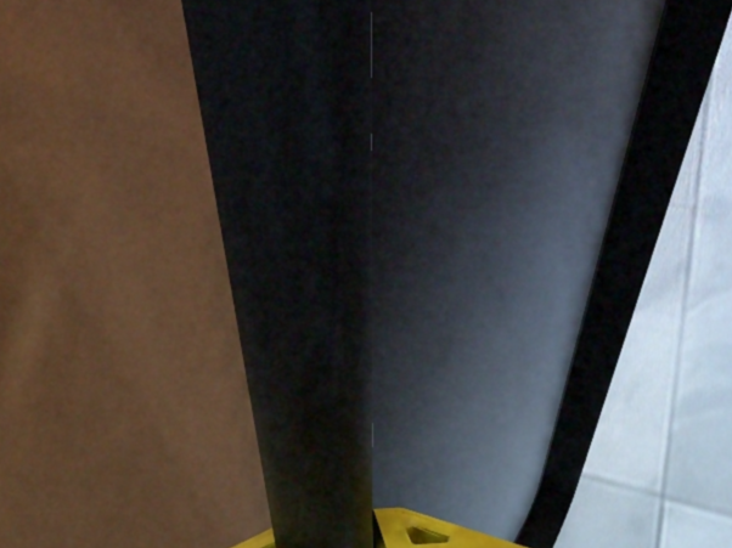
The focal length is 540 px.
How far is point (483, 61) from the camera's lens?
0.10 metres

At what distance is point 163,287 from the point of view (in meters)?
0.13

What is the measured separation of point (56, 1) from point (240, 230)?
0.272 ft

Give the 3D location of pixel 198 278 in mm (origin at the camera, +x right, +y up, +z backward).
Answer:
(-46, -1, -146)

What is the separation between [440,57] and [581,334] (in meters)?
0.24

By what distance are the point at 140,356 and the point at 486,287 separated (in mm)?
89

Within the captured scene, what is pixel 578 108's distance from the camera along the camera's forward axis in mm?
159

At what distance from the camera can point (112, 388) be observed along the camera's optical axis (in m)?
0.12

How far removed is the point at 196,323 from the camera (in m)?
0.15

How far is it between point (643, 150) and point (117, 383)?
0.744 feet

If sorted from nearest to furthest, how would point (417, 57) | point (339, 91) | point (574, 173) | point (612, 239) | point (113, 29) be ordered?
point (339, 91), point (417, 57), point (113, 29), point (574, 173), point (612, 239)

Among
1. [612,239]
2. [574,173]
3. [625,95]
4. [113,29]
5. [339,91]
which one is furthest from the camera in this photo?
[612,239]

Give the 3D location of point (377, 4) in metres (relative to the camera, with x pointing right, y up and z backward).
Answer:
(0.001, 0.035, -0.070)

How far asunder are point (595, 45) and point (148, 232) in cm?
13.0

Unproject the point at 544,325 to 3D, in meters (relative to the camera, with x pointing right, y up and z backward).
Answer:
(0.070, -0.020, -0.216)

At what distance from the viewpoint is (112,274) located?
0.12 m

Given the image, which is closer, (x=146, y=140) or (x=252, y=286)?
(x=252, y=286)

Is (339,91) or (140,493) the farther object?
(140,493)

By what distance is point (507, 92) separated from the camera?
0.373 ft

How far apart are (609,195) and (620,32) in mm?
85

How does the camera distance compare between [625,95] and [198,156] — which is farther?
[625,95]

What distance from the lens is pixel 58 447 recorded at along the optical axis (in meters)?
0.11

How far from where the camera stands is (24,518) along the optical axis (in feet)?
0.34
